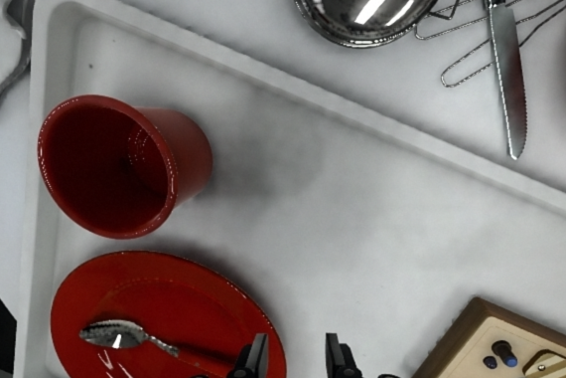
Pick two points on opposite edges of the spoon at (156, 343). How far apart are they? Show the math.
Actual size: about 15.6 cm
Endpoints: (87, 326), (230, 363)
Size in the image = sqrt((230 - 87)^2 + (363 - 326)^2) = 148 px
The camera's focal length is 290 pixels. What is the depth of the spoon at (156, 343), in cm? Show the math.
Distance from the camera = focal length * actual size / size in the image = 290 * 15.6 / 148 = 30.6 cm
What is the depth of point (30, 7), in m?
0.229
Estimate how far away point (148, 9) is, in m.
0.230
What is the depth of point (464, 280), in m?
0.272
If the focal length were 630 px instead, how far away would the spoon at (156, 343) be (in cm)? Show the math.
Distance from the camera = focal length * actual size / size in the image = 630 * 15.6 / 148 = 66.4 cm
